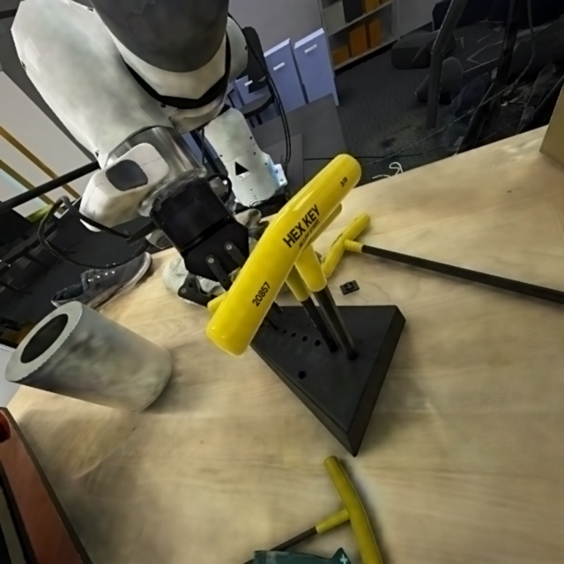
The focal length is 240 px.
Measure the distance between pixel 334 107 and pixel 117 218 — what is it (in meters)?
1.229

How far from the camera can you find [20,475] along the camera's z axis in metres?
0.297

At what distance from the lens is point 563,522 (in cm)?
16.3

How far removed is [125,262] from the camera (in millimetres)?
338

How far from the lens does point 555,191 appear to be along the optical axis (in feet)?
1.016

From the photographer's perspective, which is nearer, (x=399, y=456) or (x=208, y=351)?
(x=399, y=456)

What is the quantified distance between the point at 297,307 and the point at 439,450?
0.198 meters

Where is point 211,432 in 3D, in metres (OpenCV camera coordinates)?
(-0.087, 0.184, 0.296)

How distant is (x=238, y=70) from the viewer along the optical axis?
21.72 inches

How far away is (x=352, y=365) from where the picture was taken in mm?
234

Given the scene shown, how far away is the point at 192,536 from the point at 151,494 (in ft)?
0.244

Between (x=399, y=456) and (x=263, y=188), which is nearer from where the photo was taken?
(x=399, y=456)

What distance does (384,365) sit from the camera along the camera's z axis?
0.248m

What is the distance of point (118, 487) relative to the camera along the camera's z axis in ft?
0.984

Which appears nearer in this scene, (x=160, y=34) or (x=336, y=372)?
(x=160, y=34)

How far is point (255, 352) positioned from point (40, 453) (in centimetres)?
38.9

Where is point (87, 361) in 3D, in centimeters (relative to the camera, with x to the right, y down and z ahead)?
(-22.6, 9.3, 28.1)
